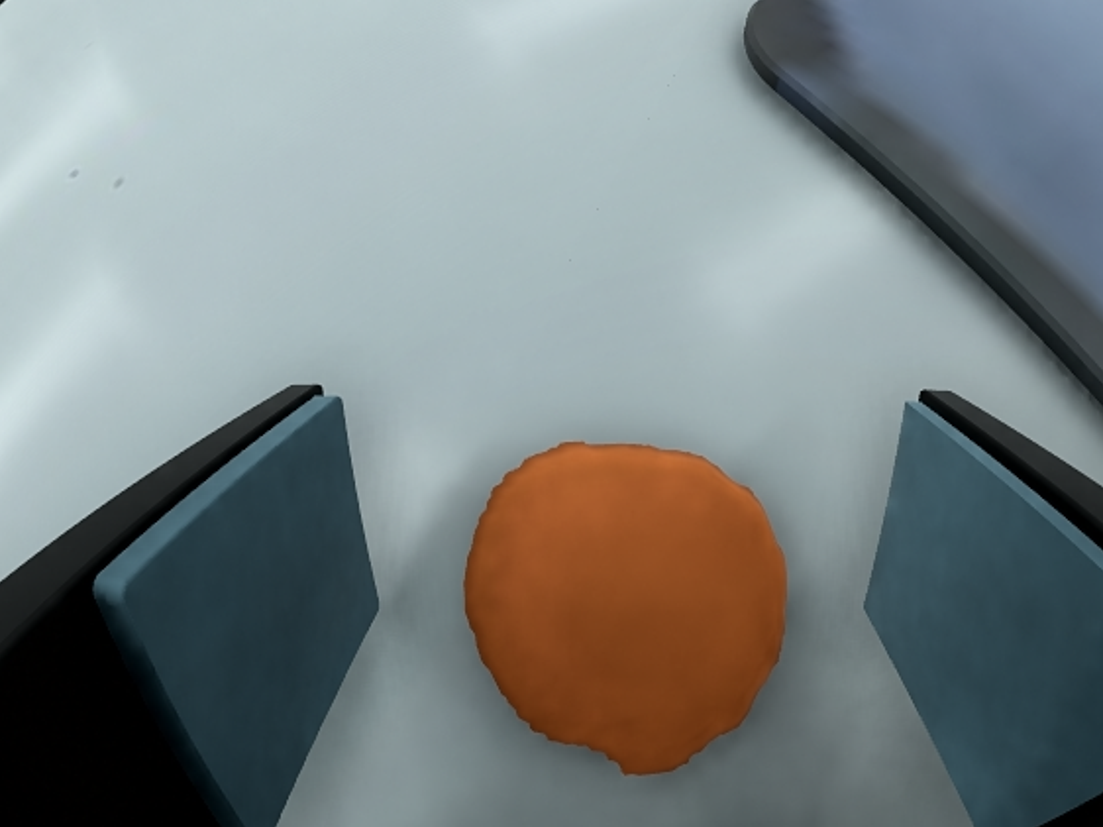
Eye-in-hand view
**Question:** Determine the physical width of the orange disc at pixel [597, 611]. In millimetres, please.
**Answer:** approximately 45 millimetres

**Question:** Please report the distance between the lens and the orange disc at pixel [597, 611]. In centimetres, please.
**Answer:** approximately 7.9 centimetres

